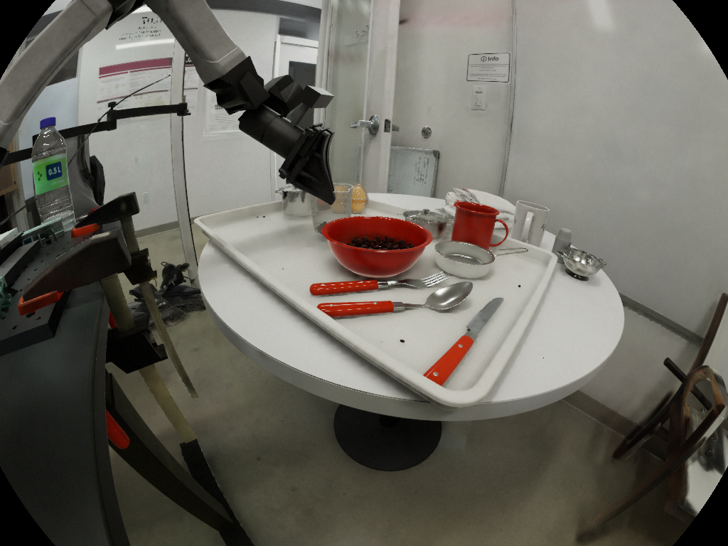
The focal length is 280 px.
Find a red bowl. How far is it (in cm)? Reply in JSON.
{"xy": [365, 225], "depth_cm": 48.0}
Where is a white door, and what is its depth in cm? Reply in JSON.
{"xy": [384, 104], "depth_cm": 100.8}
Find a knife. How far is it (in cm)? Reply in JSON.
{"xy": [454, 352], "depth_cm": 24.9}
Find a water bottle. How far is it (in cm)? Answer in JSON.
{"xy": [56, 206], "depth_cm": 23.8}
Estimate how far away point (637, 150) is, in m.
0.56
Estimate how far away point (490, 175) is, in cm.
107.4
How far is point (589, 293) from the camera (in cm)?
39.5
